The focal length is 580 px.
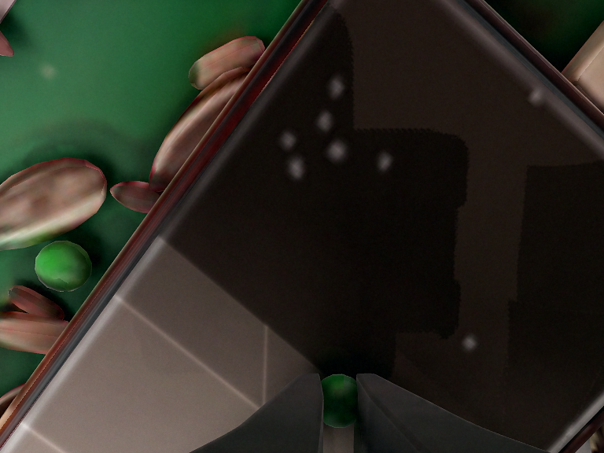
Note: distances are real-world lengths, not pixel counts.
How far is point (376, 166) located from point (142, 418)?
0.166 feet

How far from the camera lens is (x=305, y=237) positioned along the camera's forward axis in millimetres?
81

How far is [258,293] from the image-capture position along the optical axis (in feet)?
0.272

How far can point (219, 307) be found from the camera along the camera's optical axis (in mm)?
83

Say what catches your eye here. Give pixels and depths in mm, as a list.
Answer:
- seed shell (26, 206): 89 mm

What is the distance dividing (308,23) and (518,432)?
0.068 meters

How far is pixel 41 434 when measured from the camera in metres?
0.087

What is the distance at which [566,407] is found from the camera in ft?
0.292

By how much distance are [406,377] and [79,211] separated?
0.056 meters

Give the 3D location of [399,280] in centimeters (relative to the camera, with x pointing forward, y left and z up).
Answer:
(8.3, -1.4, -0.8)

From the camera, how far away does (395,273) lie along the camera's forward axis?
0.083 meters

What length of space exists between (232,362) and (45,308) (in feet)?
0.113

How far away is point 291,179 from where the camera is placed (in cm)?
7.9

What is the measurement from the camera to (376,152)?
78mm

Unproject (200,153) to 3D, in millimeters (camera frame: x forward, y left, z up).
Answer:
(77, 13, 10)
